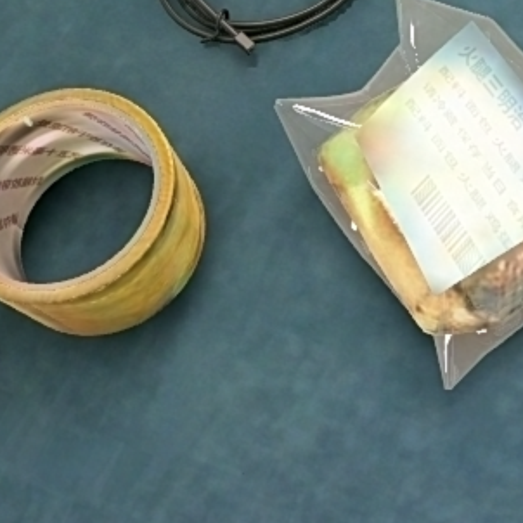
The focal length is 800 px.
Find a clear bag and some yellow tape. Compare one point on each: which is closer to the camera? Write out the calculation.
Clear bag: pixel (515, 232), depth ≈ 30.3 cm
Yellow tape: pixel (7, 160), depth ≈ 33.7 cm
Comparison: 30.3 < 33.7
Answer: clear bag
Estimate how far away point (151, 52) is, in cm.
39.8
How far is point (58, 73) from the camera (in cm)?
39.6
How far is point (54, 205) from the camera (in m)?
0.368
